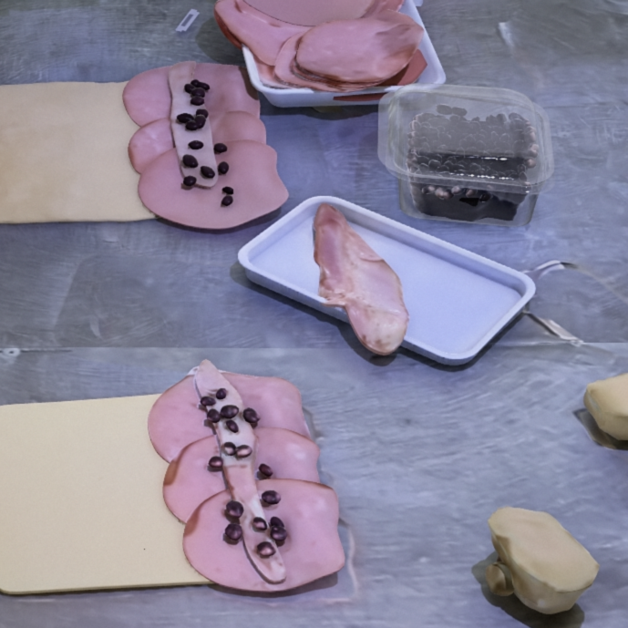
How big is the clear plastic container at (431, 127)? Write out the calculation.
True size ≈ 14.5 cm
Opposite edges: (377, 148), (554, 160)
Size in pixels = √((554 - 377)² + (160 - 148)²) = 177 px
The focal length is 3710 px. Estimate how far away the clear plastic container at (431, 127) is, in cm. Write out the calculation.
Distance = focal length × true size / size in pixels = 3710 × 14.5 / 177 = 303.9 cm
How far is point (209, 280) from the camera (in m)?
2.954
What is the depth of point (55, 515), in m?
2.699
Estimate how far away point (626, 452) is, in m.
2.792
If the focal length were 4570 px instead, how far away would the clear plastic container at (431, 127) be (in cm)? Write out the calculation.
Distance = focal length × true size / size in pixels = 4570 × 14.5 / 177 = 374.4 cm
